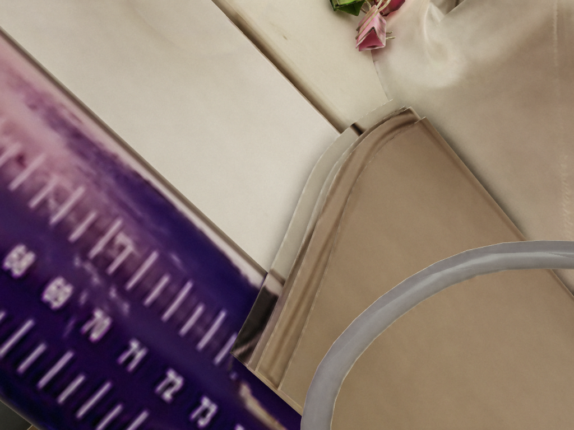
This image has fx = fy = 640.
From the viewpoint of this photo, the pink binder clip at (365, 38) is 24.6 cm away.
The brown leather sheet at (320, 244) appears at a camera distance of 15.9 cm.
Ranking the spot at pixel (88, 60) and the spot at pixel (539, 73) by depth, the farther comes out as the spot at pixel (539, 73).
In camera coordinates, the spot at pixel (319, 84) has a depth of 20.7 cm.
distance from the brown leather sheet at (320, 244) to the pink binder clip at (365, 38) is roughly 11.7 cm
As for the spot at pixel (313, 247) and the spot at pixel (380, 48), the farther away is the spot at pixel (380, 48).
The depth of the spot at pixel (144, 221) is 13.4 cm.
